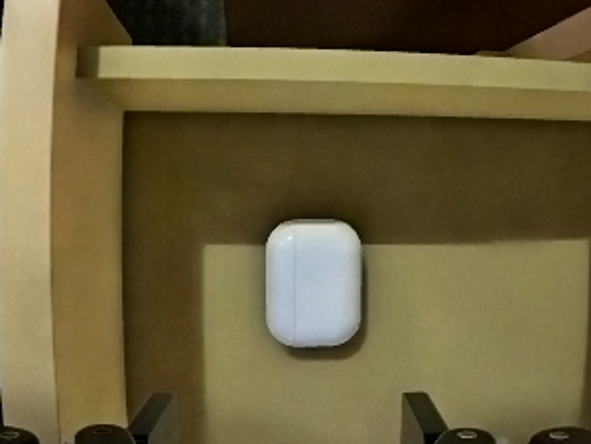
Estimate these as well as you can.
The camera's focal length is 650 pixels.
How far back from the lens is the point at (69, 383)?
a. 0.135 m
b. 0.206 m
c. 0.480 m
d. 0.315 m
b. 0.206 m
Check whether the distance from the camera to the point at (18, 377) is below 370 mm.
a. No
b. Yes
b. Yes
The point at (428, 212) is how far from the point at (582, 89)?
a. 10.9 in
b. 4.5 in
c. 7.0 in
b. 4.5 in
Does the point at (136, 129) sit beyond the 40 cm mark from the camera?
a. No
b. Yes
a. No
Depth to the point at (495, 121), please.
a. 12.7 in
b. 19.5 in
a. 12.7 in
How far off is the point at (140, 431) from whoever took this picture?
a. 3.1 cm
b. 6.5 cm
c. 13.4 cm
c. 13.4 cm
